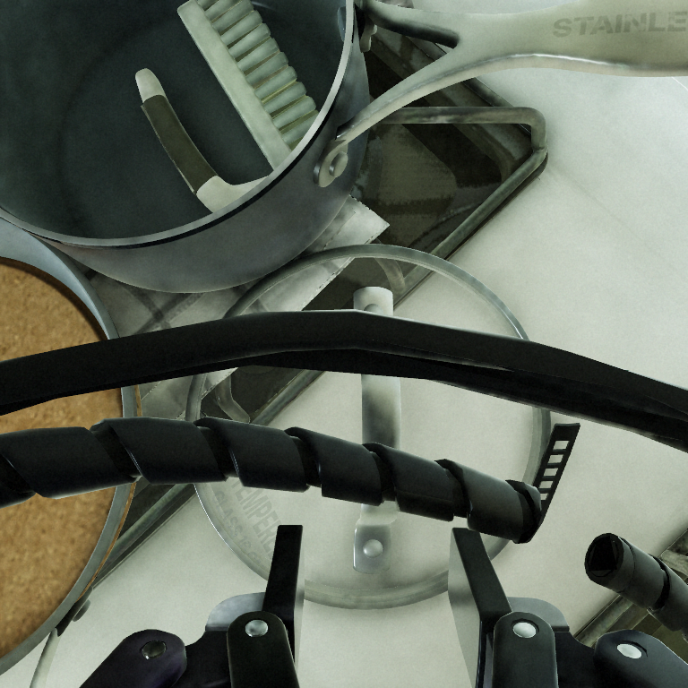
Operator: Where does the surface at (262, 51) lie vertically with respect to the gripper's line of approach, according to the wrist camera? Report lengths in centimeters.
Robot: Up 14.6 cm.
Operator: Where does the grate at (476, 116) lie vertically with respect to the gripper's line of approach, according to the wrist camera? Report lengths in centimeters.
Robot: Up 12.2 cm.
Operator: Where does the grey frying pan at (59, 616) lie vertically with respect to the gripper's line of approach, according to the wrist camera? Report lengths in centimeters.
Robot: Down 6.0 cm.
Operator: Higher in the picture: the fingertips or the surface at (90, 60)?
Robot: The surface at (90, 60).
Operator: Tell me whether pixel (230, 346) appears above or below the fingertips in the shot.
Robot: Above.
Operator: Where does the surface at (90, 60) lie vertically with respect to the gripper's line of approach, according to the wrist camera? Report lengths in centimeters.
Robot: Up 15.0 cm.
